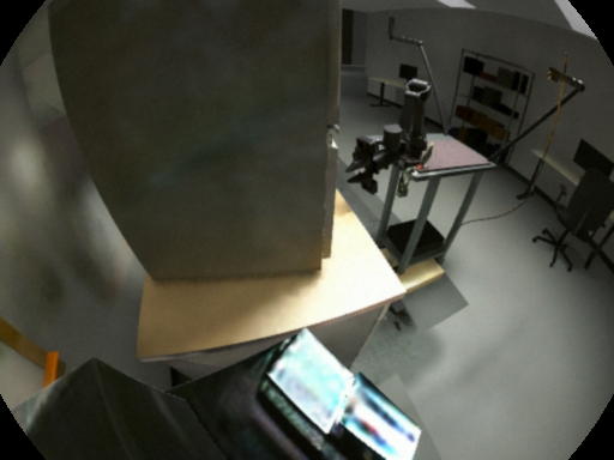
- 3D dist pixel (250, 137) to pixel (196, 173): 11 cm.
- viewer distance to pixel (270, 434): 14 cm.
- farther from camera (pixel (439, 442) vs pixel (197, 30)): Pixel (439, 442).
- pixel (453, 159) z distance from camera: 99 cm.
